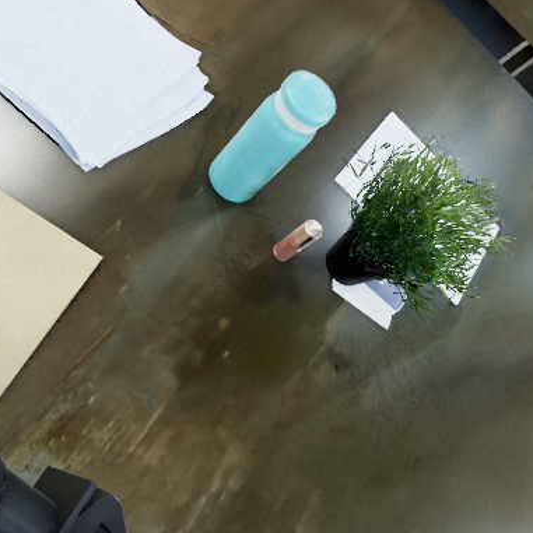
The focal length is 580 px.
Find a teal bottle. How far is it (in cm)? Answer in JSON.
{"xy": [239, 181], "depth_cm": 71.7}
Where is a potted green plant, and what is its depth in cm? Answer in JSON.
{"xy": [357, 253], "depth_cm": 71.1}
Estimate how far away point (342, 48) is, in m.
1.011
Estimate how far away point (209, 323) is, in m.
0.677
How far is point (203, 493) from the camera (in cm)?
60.0
